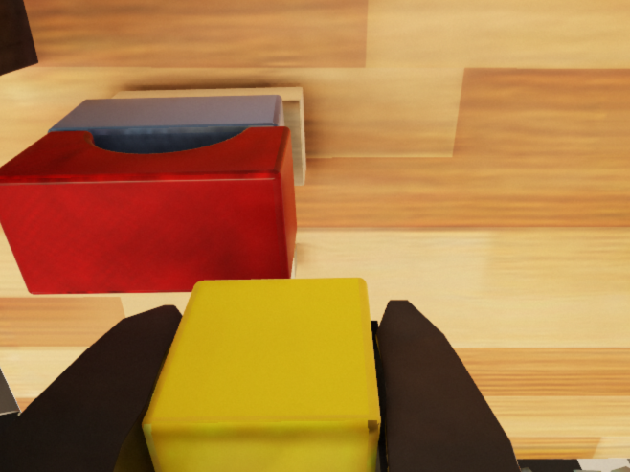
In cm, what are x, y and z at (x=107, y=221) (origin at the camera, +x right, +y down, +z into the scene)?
(-4.4, -0.3, 10.9)

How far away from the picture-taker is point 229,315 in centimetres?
7.7

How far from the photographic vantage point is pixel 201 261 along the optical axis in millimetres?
114

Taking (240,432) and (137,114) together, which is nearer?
(240,432)

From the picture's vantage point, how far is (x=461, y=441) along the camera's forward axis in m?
0.06

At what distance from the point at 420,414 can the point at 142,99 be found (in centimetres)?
12.7

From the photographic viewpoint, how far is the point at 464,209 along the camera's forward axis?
0.624 ft

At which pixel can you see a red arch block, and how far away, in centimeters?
(150, 242), 11.2 centimeters

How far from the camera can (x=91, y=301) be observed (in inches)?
8.48

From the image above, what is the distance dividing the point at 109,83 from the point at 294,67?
0.199 ft

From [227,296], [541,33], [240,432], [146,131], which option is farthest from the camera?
[541,33]

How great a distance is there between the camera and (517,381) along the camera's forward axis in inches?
9.25

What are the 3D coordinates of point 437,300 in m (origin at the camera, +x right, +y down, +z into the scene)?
(0.051, 0.027, 0.212)

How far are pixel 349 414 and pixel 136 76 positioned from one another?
5.69 inches

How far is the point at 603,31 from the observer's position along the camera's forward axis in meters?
0.16

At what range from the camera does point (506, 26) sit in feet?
0.52

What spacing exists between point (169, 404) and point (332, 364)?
2.1 centimetres

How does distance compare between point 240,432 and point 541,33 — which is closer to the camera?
point 240,432
